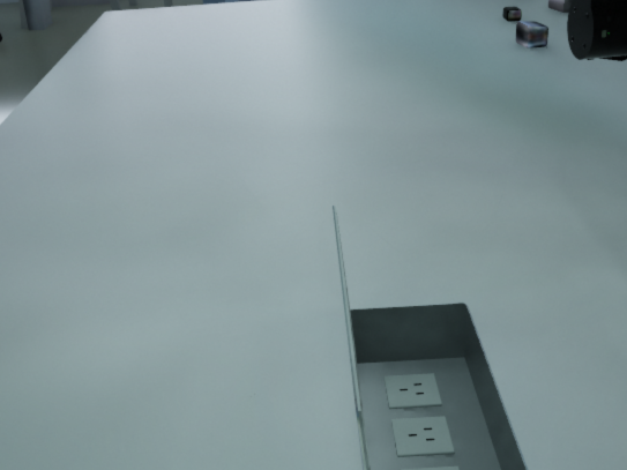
Please give distance of the rectangular panel at x=349, y=325 from the small dark block at x=531, y=32.
118.8 centimetres.

Please give distance of point x=121, y=51 from point x=482, y=275.
115.4 centimetres.

Please give distance of point x=342, y=327 from point x=385, y=423.
9.4 centimetres.

Please give distance of point x=484, y=240 from point x=371, y=291.
16.0 centimetres.

Need to know the nearer one: the rectangular panel at x=349, y=325 or point x=121, y=51.
The rectangular panel at x=349, y=325.

The small dark block at x=531, y=32 is how far from the camera?
160.9 centimetres.

I'd like the distance from the camera to point x=482, y=275.
84.6 centimetres.

